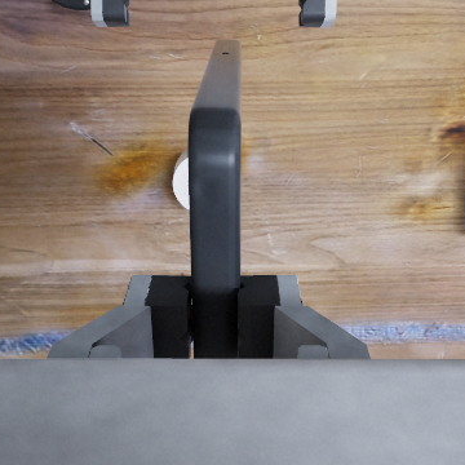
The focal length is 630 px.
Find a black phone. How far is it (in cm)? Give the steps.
Position in the image: (207, 149)
Edge pixels: (188, 198), (241, 198)
Span in pixels = 241 - 188 = 53 px
Real span ≈ 1.2 cm
Depth = focal length × real span / span in pixels = 630 × 1.2 / 53 = 14.3 cm
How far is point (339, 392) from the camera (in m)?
0.100
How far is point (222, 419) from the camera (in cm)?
9.5
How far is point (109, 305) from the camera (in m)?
0.588
